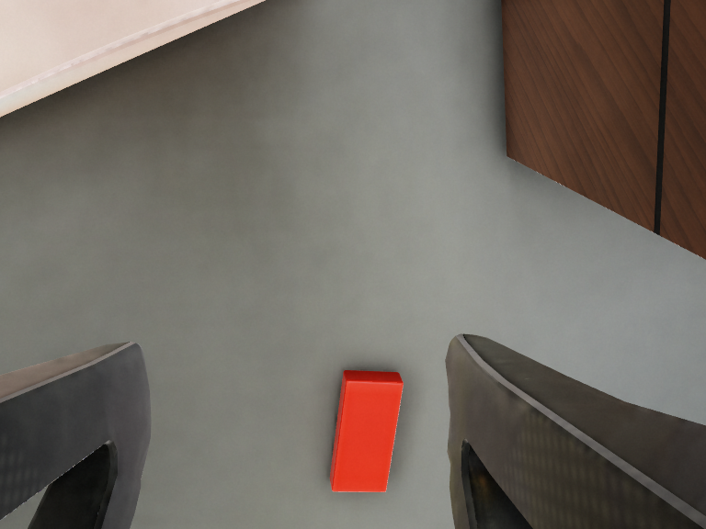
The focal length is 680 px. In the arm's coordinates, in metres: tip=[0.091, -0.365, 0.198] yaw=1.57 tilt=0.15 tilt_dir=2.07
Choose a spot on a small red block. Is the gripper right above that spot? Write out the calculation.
Small red block: at (368, 421)
Going straight down, the gripper lands at: (271, 185)
Offset right in the picture ≈ 0.028 m
Offset up in the picture ≈ -0.077 m
Picture right, in the arm's axes = (cos(yaw), sin(yaw)) = (cos(1.57), sin(1.57)) = (0.001, 1.000)
Picture up, in the arm's axes = (-sin(yaw), cos(yaw)) = (-1.000, 0.001)
Move = offset right · picture right + offset up · picture up = 0.028 · (0.001, 1.000) + (-0.077) · (-1.000, 0.001) = (0.077, 0.028) m
New position = tip + move = (0.091, -0.365) + (0.077, 0.028) = (0.168, -0.337) m
Length of the move = √(0.077² + 0.028²) = 0.082 m
Lined up (within 0.02 m)? 0.082 ≥ 0.02, so no
